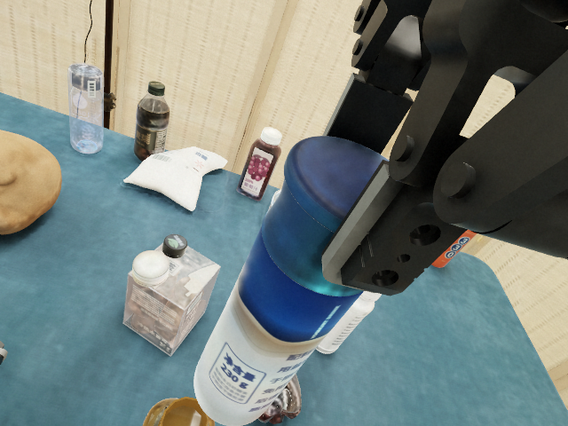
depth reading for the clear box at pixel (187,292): 0.404 metres
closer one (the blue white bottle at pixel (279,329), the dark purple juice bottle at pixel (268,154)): The blue white bottle
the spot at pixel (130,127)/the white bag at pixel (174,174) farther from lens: The spot at pixel (130,127)
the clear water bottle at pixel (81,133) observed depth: 0.647 metres
